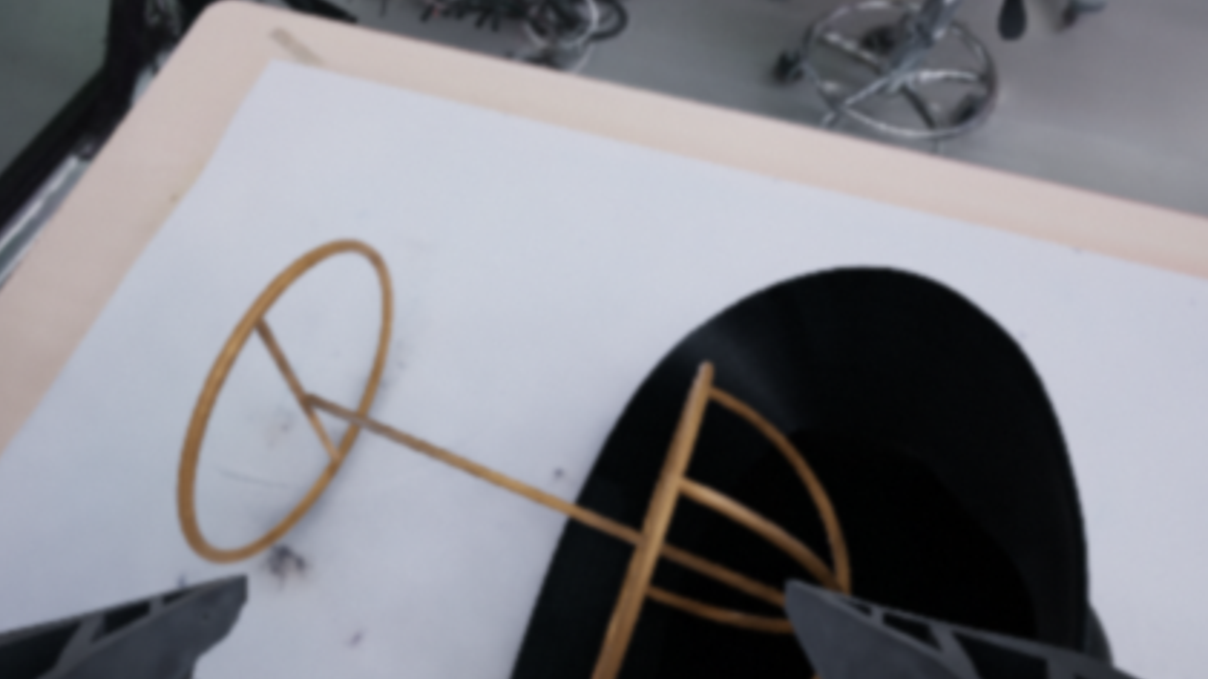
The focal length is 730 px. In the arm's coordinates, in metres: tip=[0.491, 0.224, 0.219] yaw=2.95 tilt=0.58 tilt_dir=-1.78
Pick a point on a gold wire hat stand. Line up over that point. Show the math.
Gold wire hat stand: pixel (628, 614)
Where the gripper would land: (508, 662)
Gap right in the image ~ 0.038 m
Gap up in the image ~ 0.009 m
Image right, in the arm's axes = (cos(yaw), sin(yaw)) = (cos(2.95), sin(2.95)) = (-0.982, 0.190)
Image up, in the arm's axes = (-sin(yaw), cos(yaw)) = (-0.190, -0.982)
Move = gap right * image right + gap up * image up = 0.038 * (-0.982, 0.190) + 0.009 * (-0.190, -0.982) = (-0.039, -0.002) m
Target = tip + move = (0.491, 0.224) + (-0.039, -0.002) = (0.452, 0.222) m
Distance to move = sqrt((-0.039)**2 + (-0.002)**2) = 0.039 m
Lined up before the move (within 0.02 m)? 0.039 >= 0.02, so no
